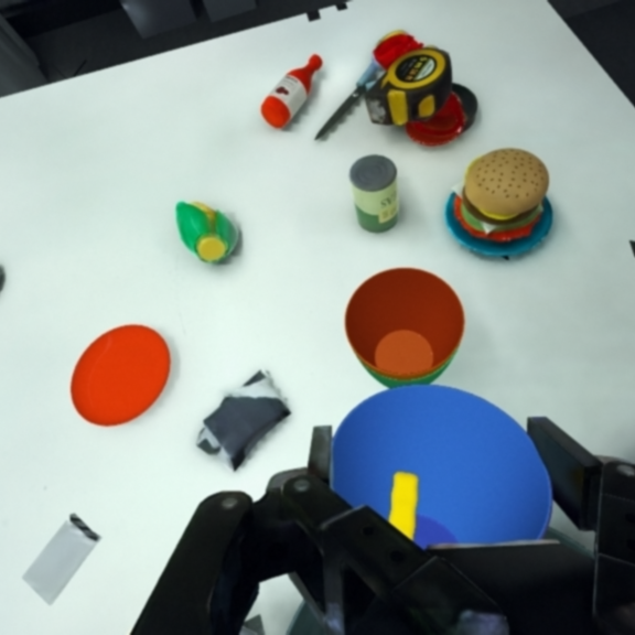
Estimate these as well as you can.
How far in the gripper's pointing direction does the orange cup at (x=422, y=315) lie beyond the fingertips? Roughly is fine. -> 0.16m.
How far to go forward till I'm level with the green can? Roughly is fine. -> 0.23m in the pointing direction.
My fingers need to get to the green toy corn. Left or right, up or down, forward or back, by how much each? Roughly is fine. -> Looks like 0.16m to the left, 0.09m up and 0.25m forward.
find the forward offset of the toy burger at (x=497, y=191) from the fingertips along the approach axis
Roughly is fine. -> That'd be 0.20m.
